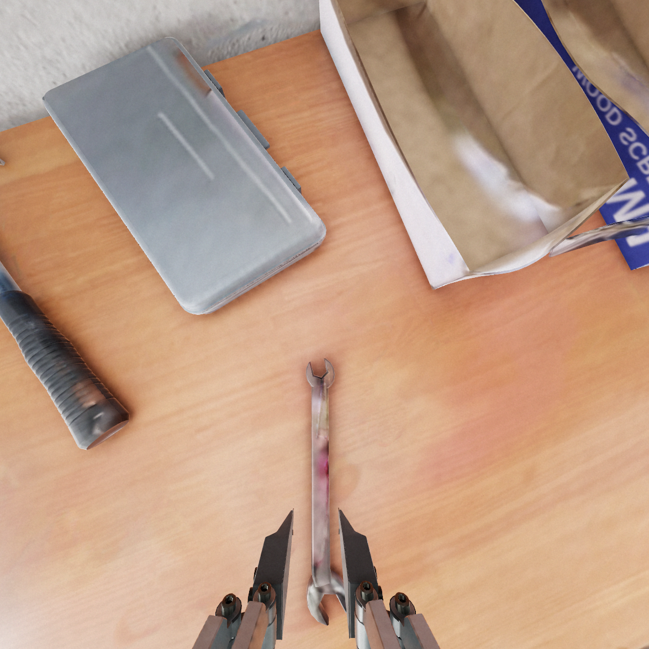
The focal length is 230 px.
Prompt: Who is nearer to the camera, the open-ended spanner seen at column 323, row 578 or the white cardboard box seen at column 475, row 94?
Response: Between the open-ended spanner seen at column 323, row 578 and the white cardboard box seen at column 475, row 94, the one more in the foreground is the open-ended spanner.

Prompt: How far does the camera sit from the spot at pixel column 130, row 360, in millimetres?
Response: The spot at pixel column 130, row 360 appears at a camera distance of 196 mm.

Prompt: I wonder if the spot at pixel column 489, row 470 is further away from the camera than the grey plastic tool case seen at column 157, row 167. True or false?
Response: true

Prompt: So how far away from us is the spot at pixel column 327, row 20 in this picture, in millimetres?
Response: Looking through the camera, the spot at pixel column 327, row 20 is about 194 mm away.

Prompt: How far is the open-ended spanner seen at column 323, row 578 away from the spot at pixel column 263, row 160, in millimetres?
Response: The Euclidean distance from the open-ended spanner seen at column 323, row 578 to the spot at pixel column 263, row 160 measures 318 mm.

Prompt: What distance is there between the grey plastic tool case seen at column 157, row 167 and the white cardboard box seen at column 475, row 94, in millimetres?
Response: The vector from the grey plastic tool case seen at column 157, row 167 to the white cardboard box seen at column 475, row 94 has a length of 306 mm.

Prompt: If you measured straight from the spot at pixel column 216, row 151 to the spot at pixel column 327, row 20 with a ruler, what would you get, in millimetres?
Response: The 3D distance between the spot at pixel column 216, row 151 and the spot at pixel column 327, row 20 comes to 161 mm.

